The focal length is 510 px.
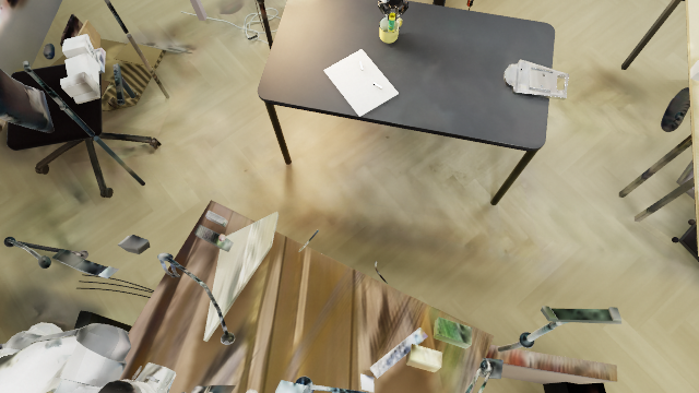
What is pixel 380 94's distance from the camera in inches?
90.93

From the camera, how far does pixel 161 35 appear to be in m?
3.374

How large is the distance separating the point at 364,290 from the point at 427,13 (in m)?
1.401

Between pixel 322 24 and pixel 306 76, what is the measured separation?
30.8cm

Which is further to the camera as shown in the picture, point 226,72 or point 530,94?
point 226,72

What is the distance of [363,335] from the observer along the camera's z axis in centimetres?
186.0

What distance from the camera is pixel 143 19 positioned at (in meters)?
3.427

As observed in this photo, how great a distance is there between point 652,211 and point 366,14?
179.7 cm

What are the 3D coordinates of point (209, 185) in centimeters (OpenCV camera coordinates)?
(-81.2, -6.6, 296.5)

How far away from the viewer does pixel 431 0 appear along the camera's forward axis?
344.8 centimetres

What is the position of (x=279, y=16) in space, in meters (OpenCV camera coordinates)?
(-0.470, -1.198, 3.416)

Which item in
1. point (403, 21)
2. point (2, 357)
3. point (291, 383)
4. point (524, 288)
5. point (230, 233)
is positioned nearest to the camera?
point (2, 357)

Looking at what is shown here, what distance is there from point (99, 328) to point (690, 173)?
2.880m

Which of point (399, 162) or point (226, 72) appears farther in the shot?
point (226, 72)

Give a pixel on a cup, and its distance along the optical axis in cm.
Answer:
(383,36), 238.0 cm

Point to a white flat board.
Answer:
(365, 81)

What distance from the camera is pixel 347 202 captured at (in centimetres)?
291.0

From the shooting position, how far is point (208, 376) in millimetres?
1809

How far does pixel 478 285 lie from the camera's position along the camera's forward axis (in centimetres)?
272.1
